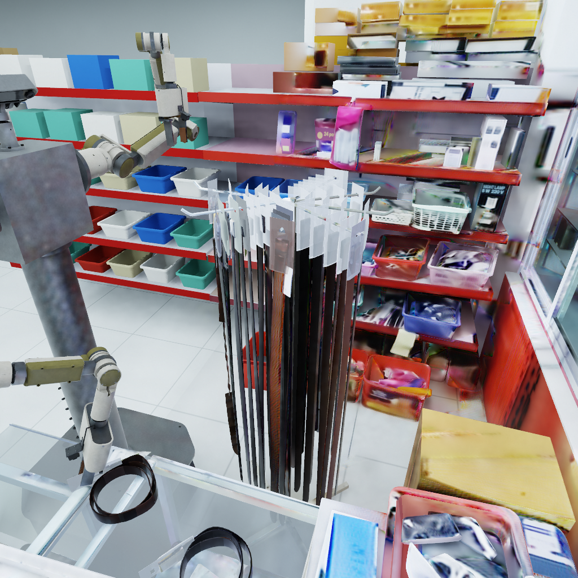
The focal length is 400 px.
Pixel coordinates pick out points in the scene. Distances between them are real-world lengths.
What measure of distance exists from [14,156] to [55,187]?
0.458ft

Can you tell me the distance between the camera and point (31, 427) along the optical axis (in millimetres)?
2344

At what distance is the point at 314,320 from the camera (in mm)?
1182

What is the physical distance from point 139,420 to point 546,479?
166.7 cm

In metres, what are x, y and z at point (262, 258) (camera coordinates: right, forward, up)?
(-0.075, 1.127, 0.085)

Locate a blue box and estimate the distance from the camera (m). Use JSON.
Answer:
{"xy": [349, 534], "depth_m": 0.783}

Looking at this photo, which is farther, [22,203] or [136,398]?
[136,398]

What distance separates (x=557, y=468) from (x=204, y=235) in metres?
2.223

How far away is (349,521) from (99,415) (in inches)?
23.72

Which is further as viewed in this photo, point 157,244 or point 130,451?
point 157,244

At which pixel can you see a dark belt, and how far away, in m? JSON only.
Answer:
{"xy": [116, 467], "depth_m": 1.042}

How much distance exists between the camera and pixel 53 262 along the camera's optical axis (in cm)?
118.8

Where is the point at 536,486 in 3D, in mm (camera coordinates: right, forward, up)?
(772, 1252, -615)

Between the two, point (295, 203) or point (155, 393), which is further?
point (155, 393)

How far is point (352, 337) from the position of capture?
4.073 ft

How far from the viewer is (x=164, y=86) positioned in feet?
4.741

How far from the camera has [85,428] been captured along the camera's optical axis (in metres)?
0.963

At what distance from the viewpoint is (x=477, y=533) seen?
81.1 cm

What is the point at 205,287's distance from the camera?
2.895 m
